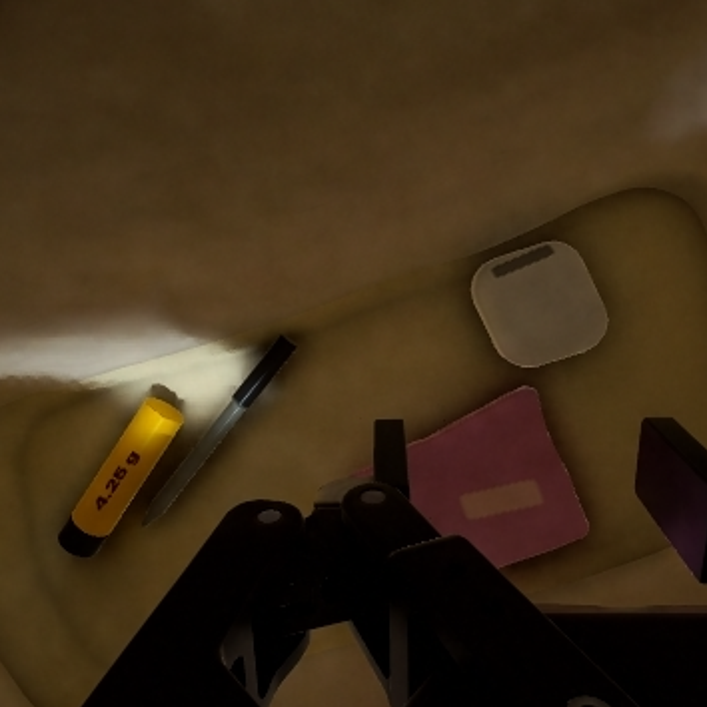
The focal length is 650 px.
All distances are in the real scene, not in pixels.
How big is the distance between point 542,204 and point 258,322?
4.12 inches

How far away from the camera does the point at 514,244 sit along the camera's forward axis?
0.233m

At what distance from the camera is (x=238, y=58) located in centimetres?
10.8

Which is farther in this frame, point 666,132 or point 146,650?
point 666,132

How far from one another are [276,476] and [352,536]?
0.449ft

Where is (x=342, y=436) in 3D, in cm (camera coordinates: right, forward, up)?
(-0.4, 24.6, -3.2)

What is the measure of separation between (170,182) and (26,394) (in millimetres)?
139

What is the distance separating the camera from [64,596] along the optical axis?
0.848ft

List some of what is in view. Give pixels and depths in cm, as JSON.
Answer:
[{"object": "white case", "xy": [528, 298], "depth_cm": 21.6}, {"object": "pen", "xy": [162, 504], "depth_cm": 24.6}]

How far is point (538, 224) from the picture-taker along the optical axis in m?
0.229

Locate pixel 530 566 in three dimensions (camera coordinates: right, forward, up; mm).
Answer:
(67, 245, -81)

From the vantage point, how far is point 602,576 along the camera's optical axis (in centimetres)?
23.6

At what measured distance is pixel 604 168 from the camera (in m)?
0.193

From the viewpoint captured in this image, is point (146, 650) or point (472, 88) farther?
point (472, 88)

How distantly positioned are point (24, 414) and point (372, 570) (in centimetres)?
18.5

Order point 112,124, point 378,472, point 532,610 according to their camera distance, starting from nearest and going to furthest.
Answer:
point 532,610 < point 112,124 < point 378,472

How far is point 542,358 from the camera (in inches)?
8.59

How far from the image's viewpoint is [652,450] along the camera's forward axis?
0.497 feet
